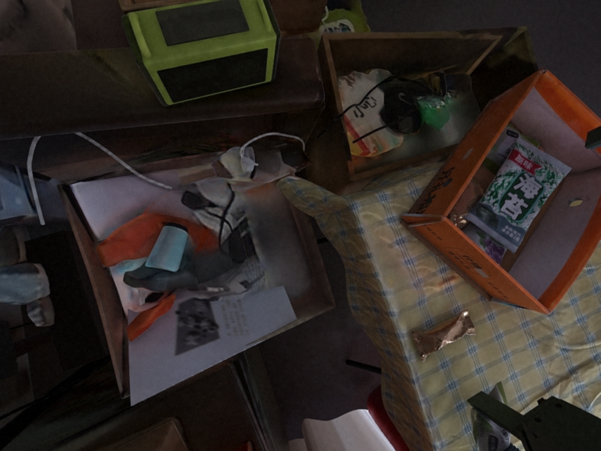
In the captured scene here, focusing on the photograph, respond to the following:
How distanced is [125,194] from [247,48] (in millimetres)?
326

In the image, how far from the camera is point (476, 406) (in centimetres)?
32.7

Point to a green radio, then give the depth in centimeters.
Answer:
(232,49), 29.1 centimeters

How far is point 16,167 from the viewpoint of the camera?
1.415 ft

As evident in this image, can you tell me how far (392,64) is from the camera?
22.01 inches

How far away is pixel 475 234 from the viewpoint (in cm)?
37.1

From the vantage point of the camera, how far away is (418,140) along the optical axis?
1.964ft

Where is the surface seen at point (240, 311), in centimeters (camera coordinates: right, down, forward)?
(-10.5, 15.2, 47.7)

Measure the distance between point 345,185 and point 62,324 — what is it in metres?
0.557

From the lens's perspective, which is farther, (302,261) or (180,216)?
(302,261)

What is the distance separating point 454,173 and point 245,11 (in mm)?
311

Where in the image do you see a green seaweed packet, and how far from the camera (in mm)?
(526, 195), 364 mm

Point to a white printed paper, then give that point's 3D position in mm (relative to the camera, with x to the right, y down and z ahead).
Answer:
[172, 358], at (-200, 207, 422)

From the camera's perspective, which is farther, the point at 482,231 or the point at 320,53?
the point at 320,53

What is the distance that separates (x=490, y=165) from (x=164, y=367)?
22.69 inches

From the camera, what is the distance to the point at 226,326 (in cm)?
45.9

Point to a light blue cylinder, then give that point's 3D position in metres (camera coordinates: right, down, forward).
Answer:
(156, 236), at (-0.244, 0.019, 0.459)

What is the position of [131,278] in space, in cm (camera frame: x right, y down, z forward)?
(-26.6, 8.4, 42.5)

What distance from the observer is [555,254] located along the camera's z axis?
36.3 cm

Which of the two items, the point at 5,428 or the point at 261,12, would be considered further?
the point at 5,428

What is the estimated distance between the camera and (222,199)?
1.662 ft
